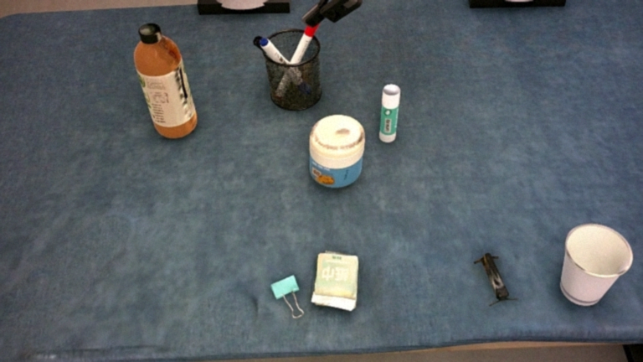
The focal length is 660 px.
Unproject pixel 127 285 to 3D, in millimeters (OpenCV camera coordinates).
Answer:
(-251, 135, 852)

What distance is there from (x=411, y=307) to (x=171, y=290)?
30.6 cm

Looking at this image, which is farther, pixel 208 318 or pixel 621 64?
pixel 621 64

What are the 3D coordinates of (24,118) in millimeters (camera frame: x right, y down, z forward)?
(-480, -101, 1064)

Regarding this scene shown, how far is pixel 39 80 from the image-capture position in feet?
3.684

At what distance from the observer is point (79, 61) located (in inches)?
45.36

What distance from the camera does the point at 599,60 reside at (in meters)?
1.097

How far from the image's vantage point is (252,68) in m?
1.121

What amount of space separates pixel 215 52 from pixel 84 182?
1.097ft

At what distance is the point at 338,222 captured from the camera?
2.962ft

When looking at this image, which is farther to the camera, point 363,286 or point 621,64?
point 621,64

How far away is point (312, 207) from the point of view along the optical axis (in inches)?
36.29

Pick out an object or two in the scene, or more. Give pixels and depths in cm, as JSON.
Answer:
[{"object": "jar", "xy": [336, 177], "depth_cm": 91.8}, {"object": "white cup", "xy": [588, 283], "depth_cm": 75.9}, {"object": "black mesh pen cup", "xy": [301, 100], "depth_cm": 105.9}, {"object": "amber drink bottle", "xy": [173, 95], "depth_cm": 95.1}, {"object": "pale green pack", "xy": [340, 284], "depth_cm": 81.0}, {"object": "red capped marker", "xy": [295, 60], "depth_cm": 102.2}]

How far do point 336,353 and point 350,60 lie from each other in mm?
526

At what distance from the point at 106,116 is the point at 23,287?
31.7 cm

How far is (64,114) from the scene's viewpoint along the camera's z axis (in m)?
1.066

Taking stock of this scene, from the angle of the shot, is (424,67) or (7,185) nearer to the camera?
(7,185)

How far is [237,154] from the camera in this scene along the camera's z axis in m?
0.993
